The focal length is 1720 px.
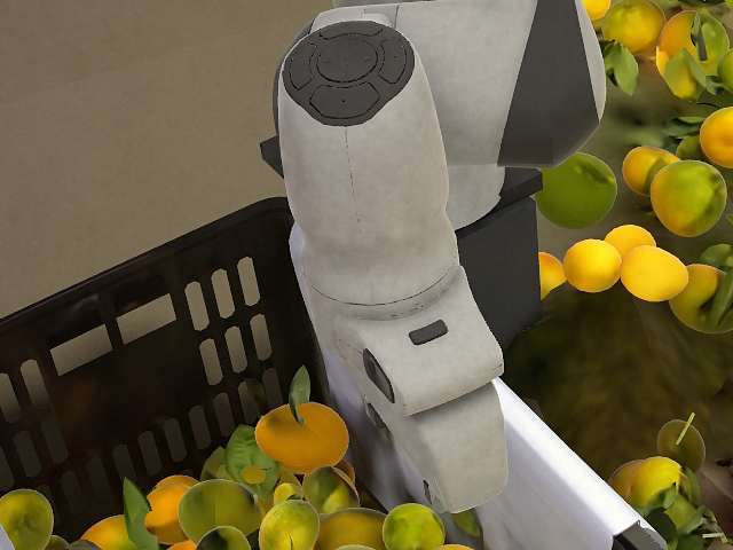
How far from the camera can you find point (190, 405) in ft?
4.640

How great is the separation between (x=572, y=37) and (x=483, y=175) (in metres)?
0.518

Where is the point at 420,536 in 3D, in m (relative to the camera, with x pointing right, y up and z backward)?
(0.040, -0.191, -1.255)

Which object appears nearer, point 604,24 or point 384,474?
point 384,474

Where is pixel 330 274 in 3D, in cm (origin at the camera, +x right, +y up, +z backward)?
(-2.0, 0.0, -93.4)

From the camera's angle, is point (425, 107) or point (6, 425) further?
point (6, 425)

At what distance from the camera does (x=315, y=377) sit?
1.470 m

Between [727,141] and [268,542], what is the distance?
678 mm

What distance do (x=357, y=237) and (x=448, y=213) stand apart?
21.74 inches

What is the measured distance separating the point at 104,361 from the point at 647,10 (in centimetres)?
86.9

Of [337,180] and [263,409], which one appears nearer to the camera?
[337,180]

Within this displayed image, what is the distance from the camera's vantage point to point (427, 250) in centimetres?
92.9

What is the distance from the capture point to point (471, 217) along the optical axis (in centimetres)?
145.9

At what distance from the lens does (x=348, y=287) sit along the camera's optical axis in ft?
3.054

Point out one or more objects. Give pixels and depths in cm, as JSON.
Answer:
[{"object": "black crate", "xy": [124, 402], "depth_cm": 137.2}, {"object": "orange", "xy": [309, 440], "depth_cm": 138.7}]

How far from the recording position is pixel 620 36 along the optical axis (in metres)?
1.936

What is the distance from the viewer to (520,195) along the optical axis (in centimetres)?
149.5

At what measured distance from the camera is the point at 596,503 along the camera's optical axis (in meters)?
1.081
